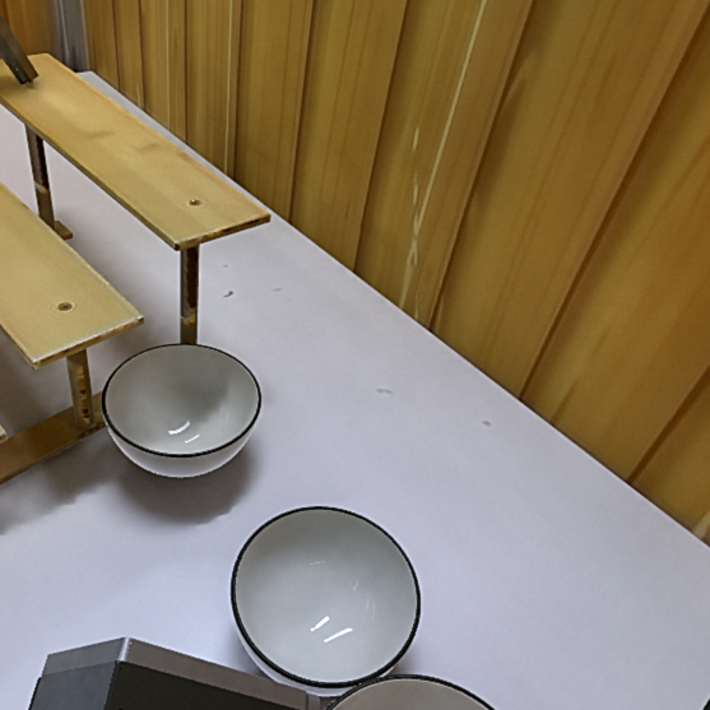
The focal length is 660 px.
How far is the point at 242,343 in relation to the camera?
62.6 cm

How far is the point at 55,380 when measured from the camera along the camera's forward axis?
552 millimetres

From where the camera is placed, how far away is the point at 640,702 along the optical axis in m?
0.44

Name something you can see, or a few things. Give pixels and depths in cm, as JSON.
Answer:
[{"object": "white bowl", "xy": [355, 607], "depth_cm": 43.6}]

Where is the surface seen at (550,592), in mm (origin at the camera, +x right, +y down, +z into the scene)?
(142, 173, 489)

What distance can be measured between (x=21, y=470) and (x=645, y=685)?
0.46m

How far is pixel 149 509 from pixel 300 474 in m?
0.12

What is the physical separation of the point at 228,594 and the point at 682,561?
35.3cm

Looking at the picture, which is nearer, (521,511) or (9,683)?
(9,683)

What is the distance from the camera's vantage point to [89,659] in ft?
0.59

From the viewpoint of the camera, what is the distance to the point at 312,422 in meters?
0.57

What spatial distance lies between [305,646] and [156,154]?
0.37 m

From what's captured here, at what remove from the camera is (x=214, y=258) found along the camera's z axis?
71.9 centimetres

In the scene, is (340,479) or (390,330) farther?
(390,330)

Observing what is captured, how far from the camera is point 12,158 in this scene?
797mm

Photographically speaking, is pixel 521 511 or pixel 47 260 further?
pixel 521 511

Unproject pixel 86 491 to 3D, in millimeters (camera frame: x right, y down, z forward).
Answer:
(-197, 100, 480)

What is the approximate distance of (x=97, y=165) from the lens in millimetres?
486
